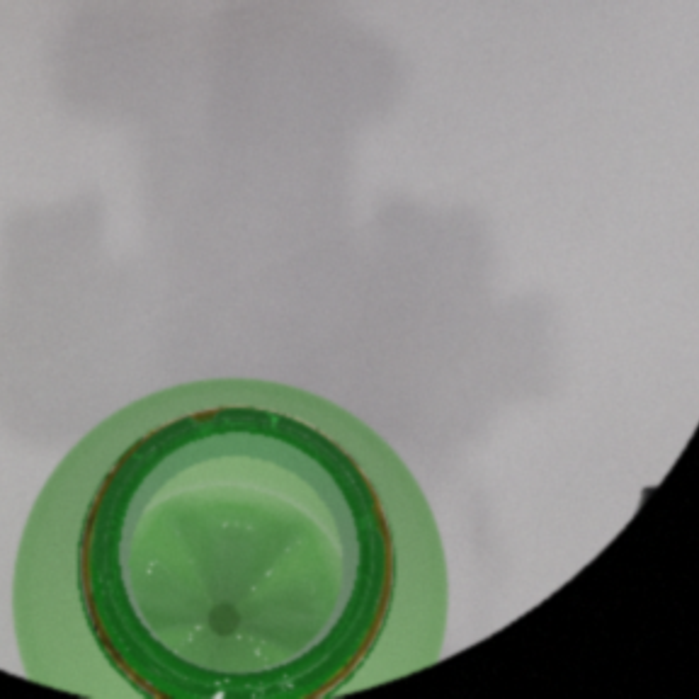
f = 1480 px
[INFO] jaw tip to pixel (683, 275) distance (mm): 280
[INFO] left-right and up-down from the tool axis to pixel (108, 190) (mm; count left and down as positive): 31, 70
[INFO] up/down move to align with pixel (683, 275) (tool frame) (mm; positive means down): 87
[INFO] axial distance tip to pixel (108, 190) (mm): 254
